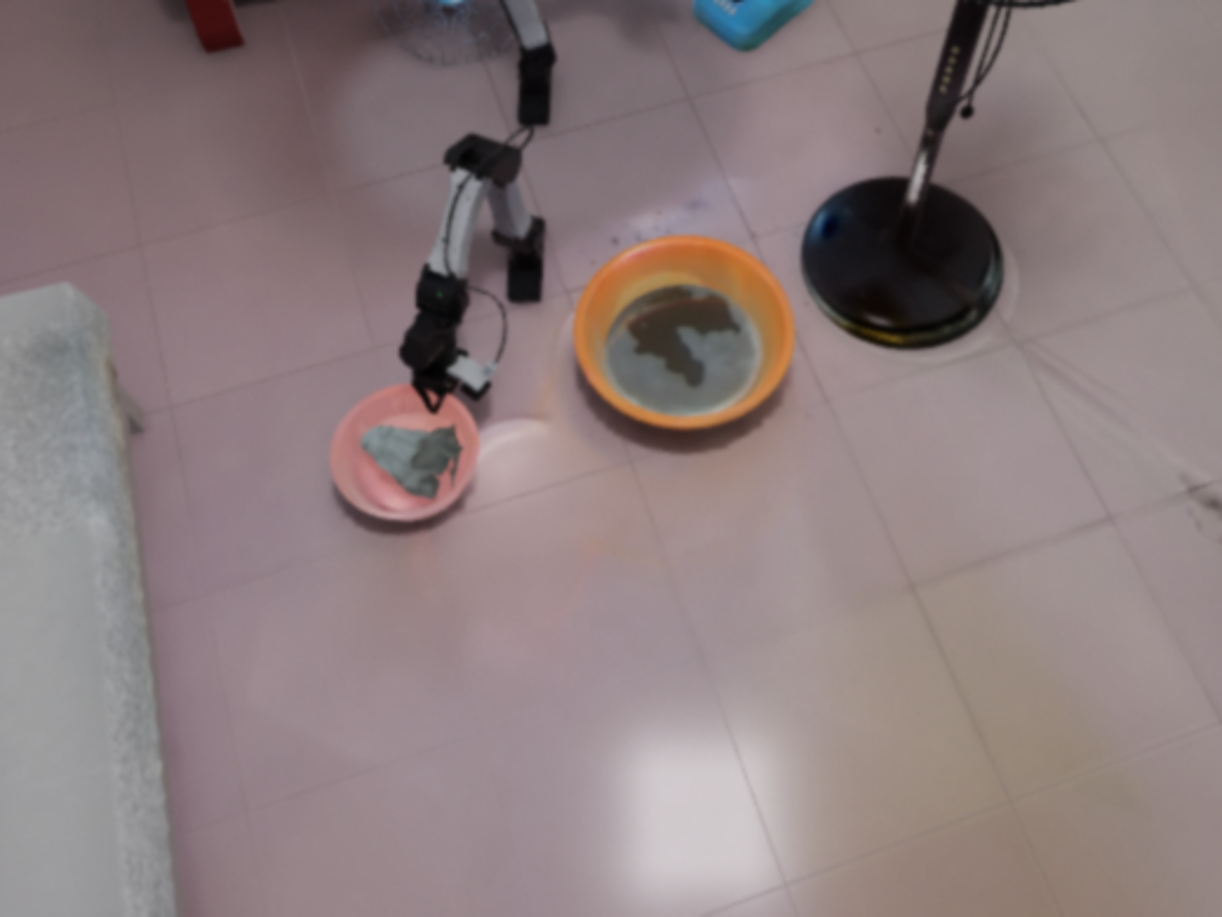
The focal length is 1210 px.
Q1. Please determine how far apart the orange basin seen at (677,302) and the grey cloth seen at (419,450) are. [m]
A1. approx. 0.59 meters

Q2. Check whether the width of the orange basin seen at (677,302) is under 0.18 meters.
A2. no

